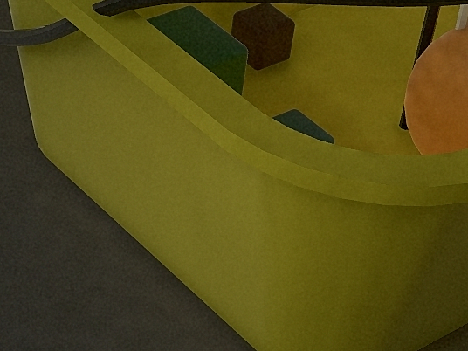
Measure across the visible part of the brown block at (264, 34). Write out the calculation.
Real span ≈ 3.6 cm
Endpoints: (254, 6), (276, 64)
Span in pixels = √((276 - 254)² + (64 - 6)²) = 62 px
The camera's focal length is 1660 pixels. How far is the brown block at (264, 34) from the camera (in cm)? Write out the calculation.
Distance = focal length · real span / span in pixels = 1660 · 3.6 / 62 = 96.4 cm
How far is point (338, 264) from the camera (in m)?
0.709
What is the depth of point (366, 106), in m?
0.946
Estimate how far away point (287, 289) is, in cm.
73.1
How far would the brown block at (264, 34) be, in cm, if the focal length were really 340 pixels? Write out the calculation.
Distance = focal length · real span / span in pixels = 340 · 3.6 / 62 = 19.7 cm
